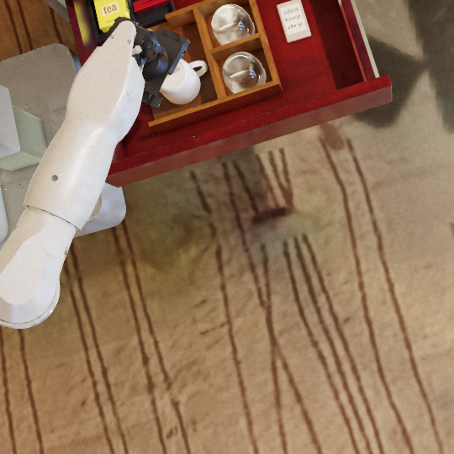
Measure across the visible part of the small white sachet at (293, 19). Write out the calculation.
Real span ~ 7.9 cm
Edge pixels: (288, 1), (299, 39)
Apparent span = sqrt((299 - 288)**2 + (39 - 1)**2) = 40 px
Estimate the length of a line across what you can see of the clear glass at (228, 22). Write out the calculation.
Real span ~ 7.3 cm
Edge pixels: (212, 28), (249, 16)
Apparent span = sqrt((249 - 212)**2 + (28 - 16)**2) = 39 px
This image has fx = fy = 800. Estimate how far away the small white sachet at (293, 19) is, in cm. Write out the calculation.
Distance from the camera = focal length * real span / apparent span = 800 * 7.9 / 40 = 158.0 cm
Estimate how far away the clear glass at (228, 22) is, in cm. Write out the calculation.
Distance from the camera = focal length * real span / apparent span = 800 * 7.3 / 39 = 149.7 cm
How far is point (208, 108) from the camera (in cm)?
151.5
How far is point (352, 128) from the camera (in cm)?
217.1
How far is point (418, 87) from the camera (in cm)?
213.9
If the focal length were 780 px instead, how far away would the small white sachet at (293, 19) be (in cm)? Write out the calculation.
Distance from the camera = focal length * real span / apparent span = 780 * 7.9 / 40 = 154.1 cm
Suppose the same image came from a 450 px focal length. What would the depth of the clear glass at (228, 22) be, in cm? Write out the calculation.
Distance from the camera = focal length * real span / apparent span = 450 * 7.3 / 39 = 84.2 cm
